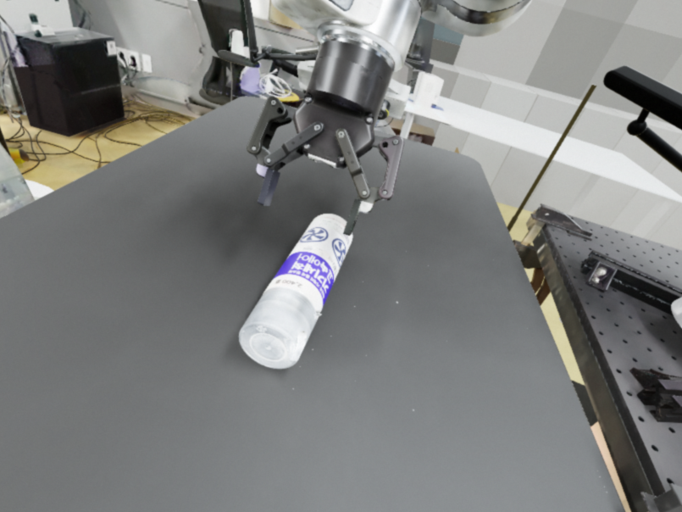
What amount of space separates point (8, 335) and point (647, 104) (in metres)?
0.895

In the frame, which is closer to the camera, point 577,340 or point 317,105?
point 317,105

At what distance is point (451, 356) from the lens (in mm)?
400

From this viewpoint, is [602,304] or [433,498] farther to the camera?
[602,304]

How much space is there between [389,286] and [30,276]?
0.394m

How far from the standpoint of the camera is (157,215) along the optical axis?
48.1 cm

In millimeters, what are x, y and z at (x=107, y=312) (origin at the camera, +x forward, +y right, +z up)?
(344, -228, -55)

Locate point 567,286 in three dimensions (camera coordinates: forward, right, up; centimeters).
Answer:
(55.4, 34.3, -4.7)

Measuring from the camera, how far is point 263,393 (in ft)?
1.033

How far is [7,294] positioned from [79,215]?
0.467 feet

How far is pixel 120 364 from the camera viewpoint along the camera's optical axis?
0.305 m

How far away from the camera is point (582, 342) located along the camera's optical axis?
1.555 feet

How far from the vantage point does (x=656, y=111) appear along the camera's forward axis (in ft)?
1.925

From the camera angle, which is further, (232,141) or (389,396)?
(232,141)

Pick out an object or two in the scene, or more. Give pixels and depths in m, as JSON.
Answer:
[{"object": "clear cylindrical container", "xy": [285, 308], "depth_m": 0.319}]

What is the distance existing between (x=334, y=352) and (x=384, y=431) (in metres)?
0.089

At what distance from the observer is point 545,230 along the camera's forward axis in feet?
2.261

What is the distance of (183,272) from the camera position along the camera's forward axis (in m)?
0.409
